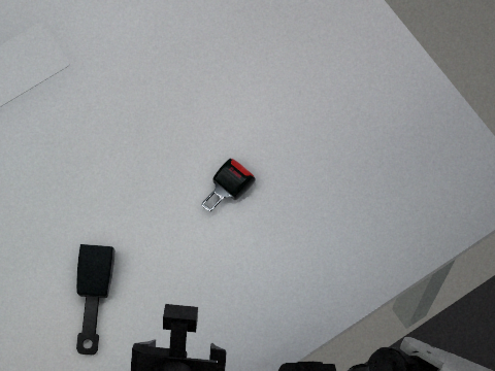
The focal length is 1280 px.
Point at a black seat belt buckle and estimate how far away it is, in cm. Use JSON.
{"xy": [102, 261], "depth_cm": 183.7}
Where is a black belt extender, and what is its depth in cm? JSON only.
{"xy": [236, 174], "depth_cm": 188.6}
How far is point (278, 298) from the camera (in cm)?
185.4
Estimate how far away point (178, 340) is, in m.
1.61
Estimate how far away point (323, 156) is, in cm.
193.1
